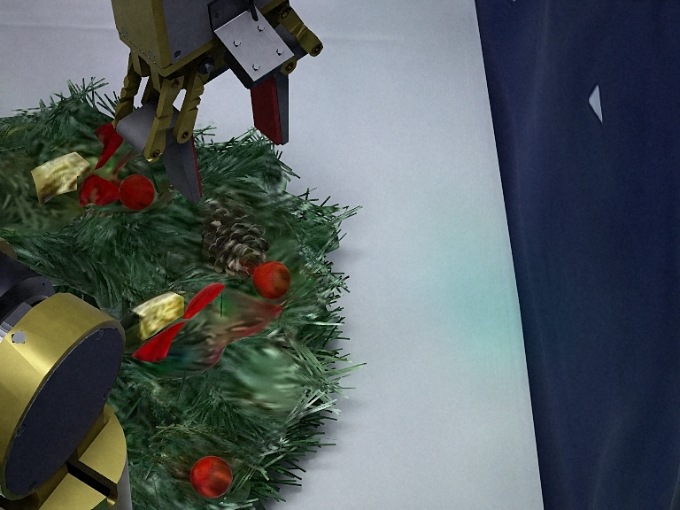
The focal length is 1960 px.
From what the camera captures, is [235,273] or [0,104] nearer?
[235,273]

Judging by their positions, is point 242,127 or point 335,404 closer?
point 335,404

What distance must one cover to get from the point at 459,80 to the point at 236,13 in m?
0.385

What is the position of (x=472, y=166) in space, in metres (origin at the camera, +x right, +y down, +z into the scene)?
(0.089, -0.060, 1.323)

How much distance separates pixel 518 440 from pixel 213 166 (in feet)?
0.828

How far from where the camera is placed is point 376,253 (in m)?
1.273

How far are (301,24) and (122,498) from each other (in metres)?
0.474

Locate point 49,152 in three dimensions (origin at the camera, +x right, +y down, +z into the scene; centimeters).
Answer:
(-18.0, -6.3, 121.3)

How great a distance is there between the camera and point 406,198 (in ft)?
4.269

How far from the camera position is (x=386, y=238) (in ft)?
4.201

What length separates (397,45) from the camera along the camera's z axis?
1380 mm

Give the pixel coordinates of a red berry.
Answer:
(135, 189)

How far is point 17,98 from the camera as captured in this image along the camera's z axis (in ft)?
4.328

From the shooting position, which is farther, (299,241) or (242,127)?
(242,127)

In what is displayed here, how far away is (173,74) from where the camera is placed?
3.330 ft

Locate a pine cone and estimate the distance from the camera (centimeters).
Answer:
(227, 244), 117.3 centimeters

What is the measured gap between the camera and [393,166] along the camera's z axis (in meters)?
1.316

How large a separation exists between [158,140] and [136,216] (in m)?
0.158

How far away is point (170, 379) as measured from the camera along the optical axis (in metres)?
1.110
